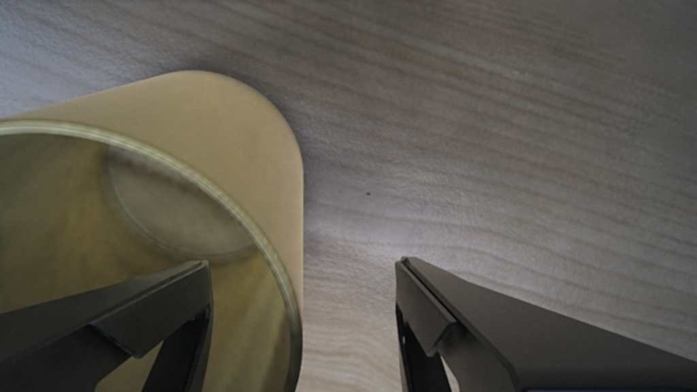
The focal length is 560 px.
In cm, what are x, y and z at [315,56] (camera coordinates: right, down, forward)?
(-1.1, -4.6, 18.7)

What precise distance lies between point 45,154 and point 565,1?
0.534 ft

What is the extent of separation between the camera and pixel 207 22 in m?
0.18

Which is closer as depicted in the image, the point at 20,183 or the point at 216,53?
the point at 20,183

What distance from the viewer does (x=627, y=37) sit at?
0.602 feet

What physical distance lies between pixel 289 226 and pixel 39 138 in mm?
72

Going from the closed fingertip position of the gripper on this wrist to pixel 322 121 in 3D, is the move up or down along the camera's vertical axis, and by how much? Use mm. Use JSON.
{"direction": "up", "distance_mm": 48}

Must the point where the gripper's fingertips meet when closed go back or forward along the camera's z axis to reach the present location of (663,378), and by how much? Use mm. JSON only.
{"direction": "back", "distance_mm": 78}

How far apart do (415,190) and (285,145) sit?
58 mm

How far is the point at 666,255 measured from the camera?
213 millimetres

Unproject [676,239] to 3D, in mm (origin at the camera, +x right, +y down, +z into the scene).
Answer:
(123, 16, 210)

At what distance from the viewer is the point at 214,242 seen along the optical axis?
0.21 m

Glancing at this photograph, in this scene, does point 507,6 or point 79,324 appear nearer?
point 79,324

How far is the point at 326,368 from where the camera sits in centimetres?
23.3

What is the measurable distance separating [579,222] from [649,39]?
0.07 meters

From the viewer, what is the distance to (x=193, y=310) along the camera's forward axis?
11.0cm

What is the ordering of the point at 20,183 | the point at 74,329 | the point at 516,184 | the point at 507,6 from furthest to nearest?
the point at 516,184
the point at 507,6
the point at 20,183
the point at 74,329

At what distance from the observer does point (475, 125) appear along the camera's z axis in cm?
19.5

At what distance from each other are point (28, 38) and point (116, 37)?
29 millimetres

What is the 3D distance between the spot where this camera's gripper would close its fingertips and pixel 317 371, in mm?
113

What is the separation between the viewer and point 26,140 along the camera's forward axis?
0.446 ft

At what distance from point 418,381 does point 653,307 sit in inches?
5.96

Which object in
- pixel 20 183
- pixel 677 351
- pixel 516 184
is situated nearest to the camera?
pixel 20 183

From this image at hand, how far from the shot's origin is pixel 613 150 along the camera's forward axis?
0.20m

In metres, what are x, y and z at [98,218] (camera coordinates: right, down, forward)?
(-0.085, 0.008, 0.191)

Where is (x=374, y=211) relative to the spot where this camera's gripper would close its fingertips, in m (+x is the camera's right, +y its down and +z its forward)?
(0.019, -0.016, 0.074)
